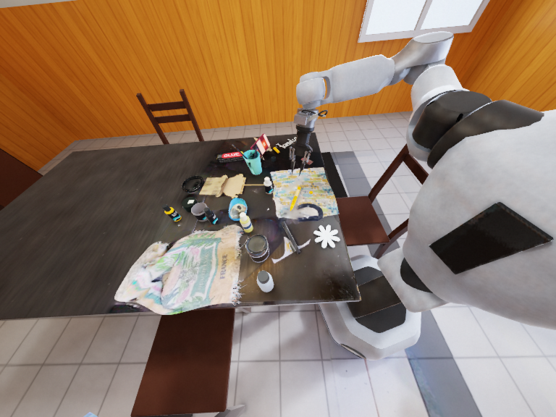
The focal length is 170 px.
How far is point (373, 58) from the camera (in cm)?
48.6
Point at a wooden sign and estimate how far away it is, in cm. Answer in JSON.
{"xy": [232, 190], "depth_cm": 80.4}
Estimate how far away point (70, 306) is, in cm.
53.9
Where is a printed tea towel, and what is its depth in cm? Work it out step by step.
Position in the image: (156, 281)
Edge pixels: (120, 284), (240, 262)
Apparent size = √((240 − 120)² + (284 − 262)²) = 122 px
True size ≈ 40.4 cm
Distance = focal length × true size / apparent size = 170 × 40.4 / 122 = 56.3 cm
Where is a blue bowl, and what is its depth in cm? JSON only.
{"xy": [237, 208], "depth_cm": 73.6}
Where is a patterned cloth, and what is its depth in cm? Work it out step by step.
Position in the image: (287, 180)
Edge pixels: (273, 197), (332, 190)
Apparent size = √((332 − 273)² + (197 − 190)²) = 59 px
True size ≈ 27.0 cm
Distance = focal length × true size / apparent size = 170 × 27.0 / 59 = 77.8 cm
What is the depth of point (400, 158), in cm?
90.9
